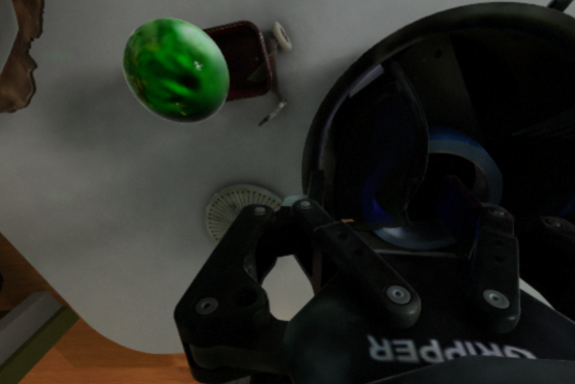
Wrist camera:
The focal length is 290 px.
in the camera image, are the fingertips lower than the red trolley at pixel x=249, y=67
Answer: yes
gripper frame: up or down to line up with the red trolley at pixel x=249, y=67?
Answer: up
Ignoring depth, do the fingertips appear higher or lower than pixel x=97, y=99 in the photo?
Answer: lower
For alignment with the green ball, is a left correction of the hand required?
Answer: yes
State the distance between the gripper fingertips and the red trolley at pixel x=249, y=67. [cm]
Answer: 13.6
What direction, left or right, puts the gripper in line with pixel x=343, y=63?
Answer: left
